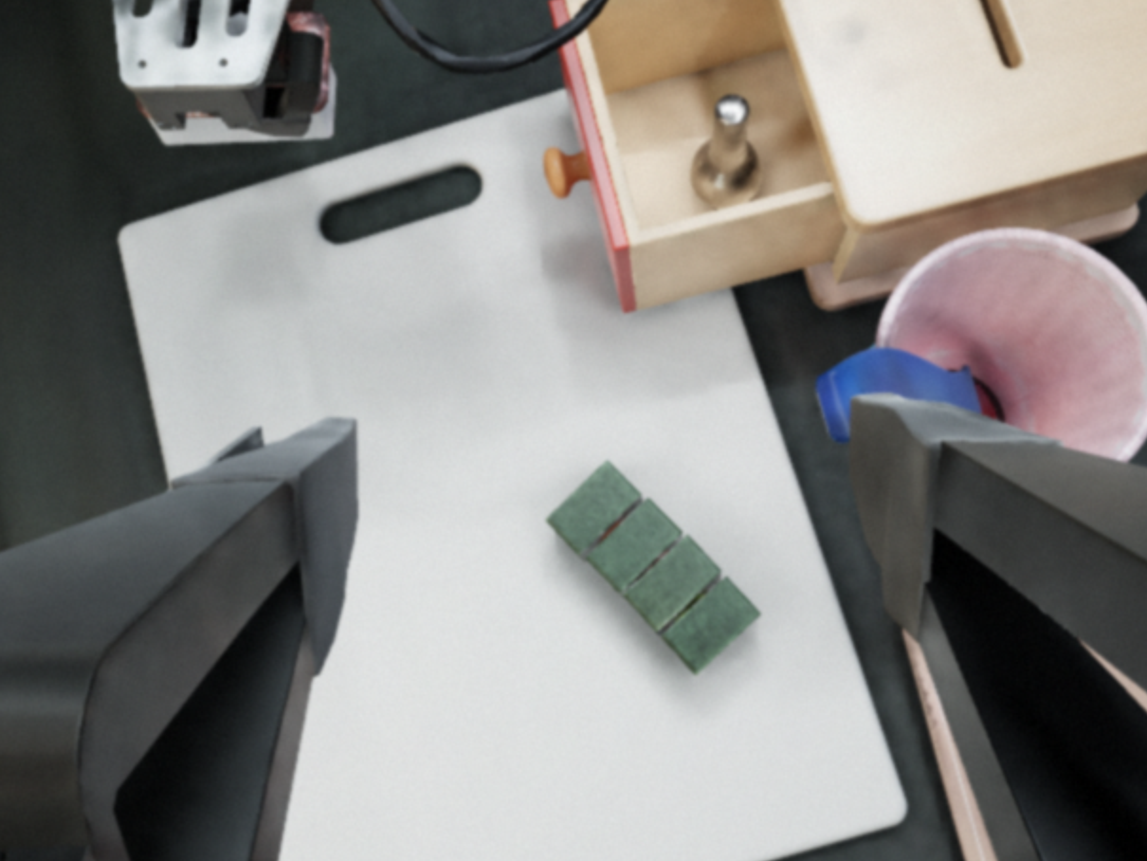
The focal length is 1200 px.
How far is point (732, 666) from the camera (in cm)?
51.2
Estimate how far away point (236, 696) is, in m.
0.12
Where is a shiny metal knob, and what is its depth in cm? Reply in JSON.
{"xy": [725, 158], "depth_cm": 51.5}
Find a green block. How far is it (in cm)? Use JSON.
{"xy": [660, 585], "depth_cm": 48.4}
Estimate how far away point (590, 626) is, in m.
0.52
